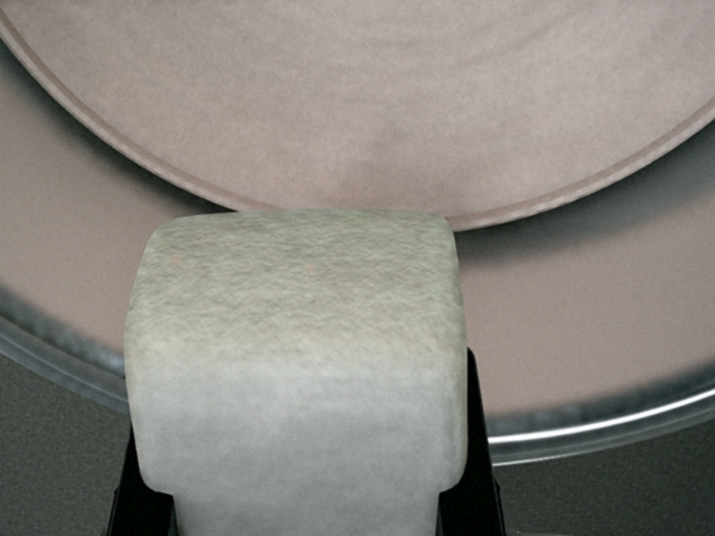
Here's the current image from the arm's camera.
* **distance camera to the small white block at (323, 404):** 0.102 meters
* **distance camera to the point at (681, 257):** 0.244 meters
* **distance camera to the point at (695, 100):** 0.252 meters
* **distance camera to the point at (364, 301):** 0.104 meters
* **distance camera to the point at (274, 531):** 0.113 meters
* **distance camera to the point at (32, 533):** 0.455 meters
